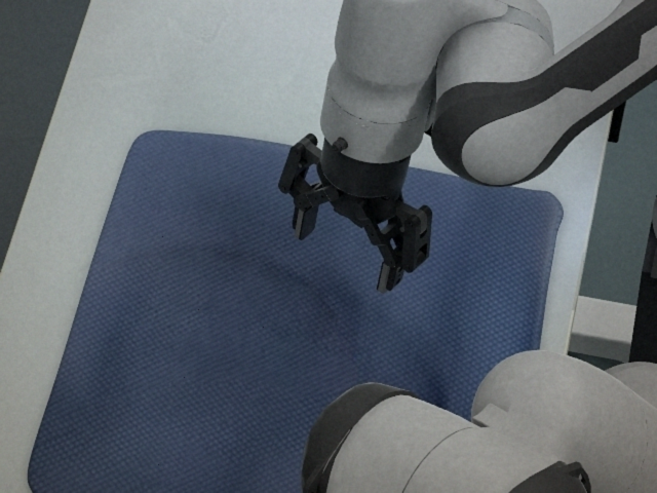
- So how far away from us is the spot at (534, 477) in this picture?
- It's 1.68 meters away.
- So how far away from us is the spot at (303, 424) in this picture?
- It's 2.35 meters away.
- So how far away from us is the spot at (546, 91) in this picture?
- It's 1.96 meters away.
- So how far away from us is the spot at (339, 253) in this picture?
- It's 2.45 meters away.
- So how far away from us is the spot at (152, 237) in this picture?
- It's 2.46 meters away.
- So how far away from us is the spot at (102, 147) in this picture?
- It's 2.53 meters away.
- What is the depth value of the spot at (265, 482)?
- It's about 2.32 meters away.
